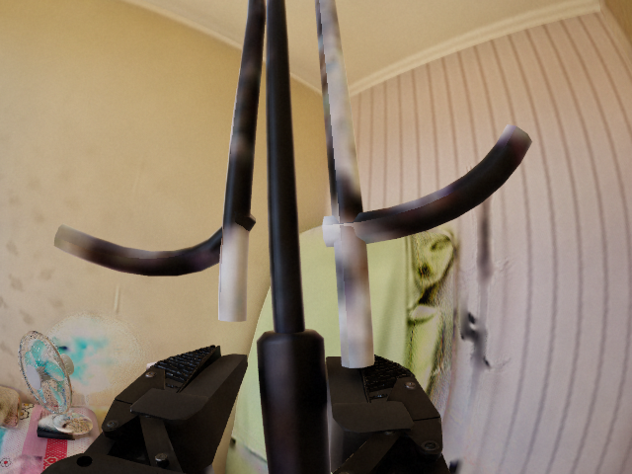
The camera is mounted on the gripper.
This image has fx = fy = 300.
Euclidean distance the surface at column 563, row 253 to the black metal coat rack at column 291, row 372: 141.4 centimetres
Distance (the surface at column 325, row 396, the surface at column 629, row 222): 148.3 centimetres
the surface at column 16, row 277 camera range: 85.2 centimetres
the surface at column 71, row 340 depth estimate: 100.9 centimetres
